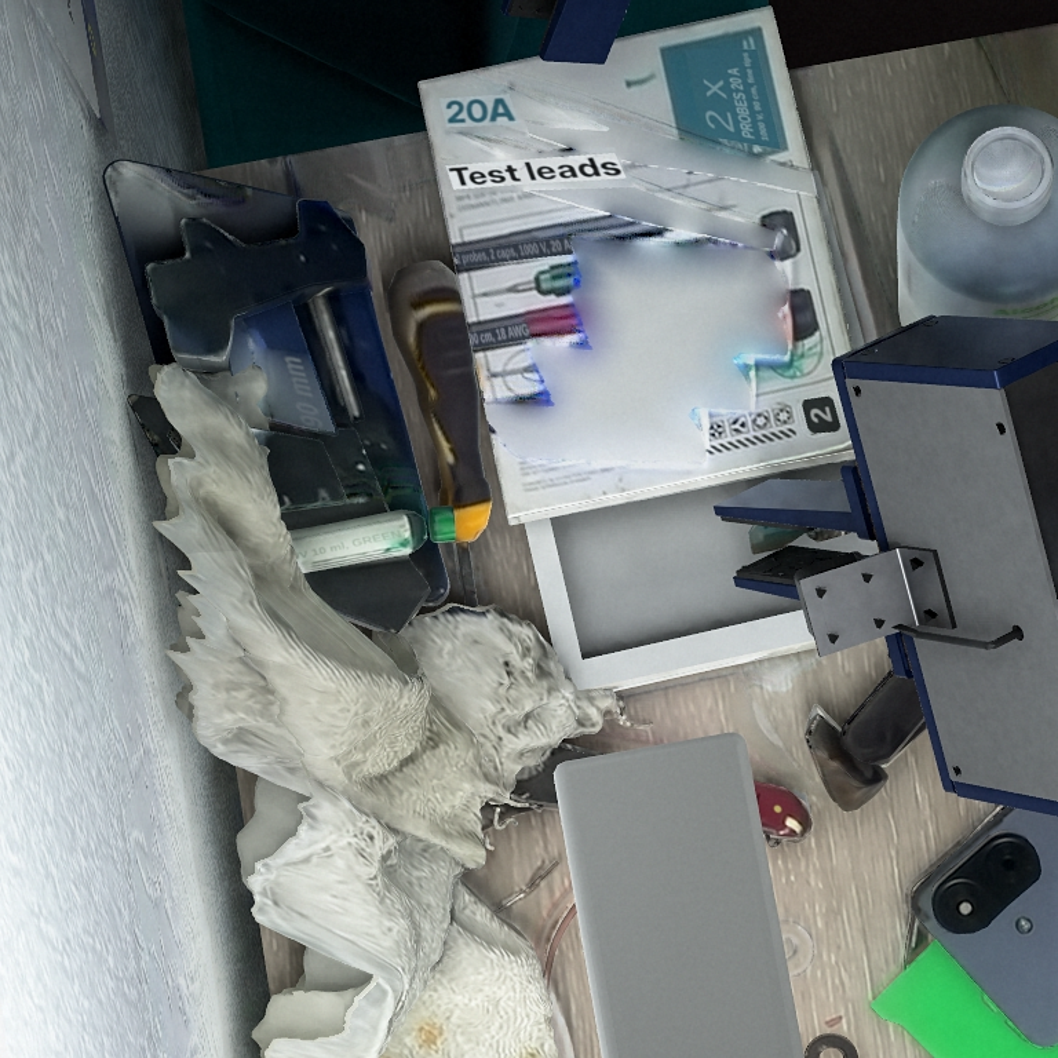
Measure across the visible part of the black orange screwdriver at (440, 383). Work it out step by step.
Physical span ≈ 10.4 cm
Opposite edges: (415, 263), (473, 541)
Apparent span = √((473 - 415)² + (541 - 263)²) = 284 px
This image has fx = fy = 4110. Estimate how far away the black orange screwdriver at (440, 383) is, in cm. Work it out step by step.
Depth = focal length · physical span / apparent span = 4110 · 10.4 / 284 = 150.5 cm
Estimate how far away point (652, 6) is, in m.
1.894
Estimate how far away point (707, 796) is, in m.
0.831
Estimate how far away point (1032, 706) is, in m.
1.305
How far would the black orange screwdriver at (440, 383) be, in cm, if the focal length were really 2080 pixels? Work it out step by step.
Depth = focal length · physical span / apparent span = 2080 · 10.4 / 284 = 76.2 cm
